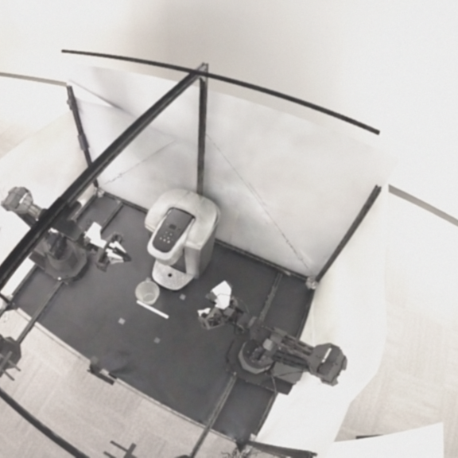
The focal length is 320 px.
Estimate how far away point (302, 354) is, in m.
0.80
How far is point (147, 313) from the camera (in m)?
1.26
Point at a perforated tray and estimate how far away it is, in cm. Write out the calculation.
Pixel: (174, 273)
Opposite edges: (153, 270), (185, 284)
Apparent size = √((185 - 153)² + (284 - 270)²) = 35 px
Real size ≈ 15.4 cm
Depth = focal length × real size / apparent size = 320 × 15.4 / 35 = 140.8 cm
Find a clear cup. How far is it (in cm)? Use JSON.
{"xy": [142, 293], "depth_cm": 129.5}
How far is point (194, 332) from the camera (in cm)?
121.7
